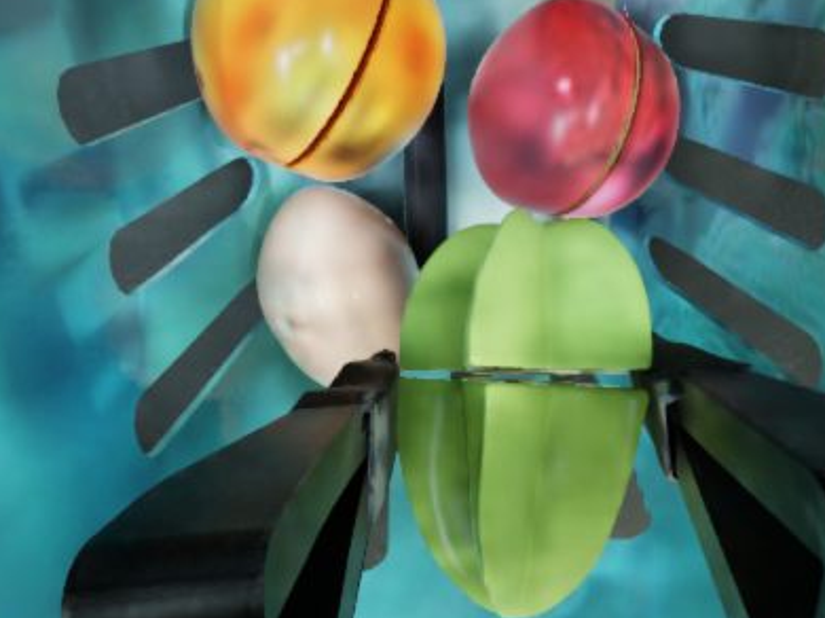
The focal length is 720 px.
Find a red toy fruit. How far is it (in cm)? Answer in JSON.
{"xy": [559, 58], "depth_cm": 16.3}
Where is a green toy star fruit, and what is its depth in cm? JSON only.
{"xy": [544, 303], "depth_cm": 13.3}
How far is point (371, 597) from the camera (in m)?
0.160
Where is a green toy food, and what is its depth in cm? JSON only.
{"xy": [527, 489], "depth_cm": 12.9}
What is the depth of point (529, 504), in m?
0.130
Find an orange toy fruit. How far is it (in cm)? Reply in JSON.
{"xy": [286, 85], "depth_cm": 14.8}
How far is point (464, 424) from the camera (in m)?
0.138
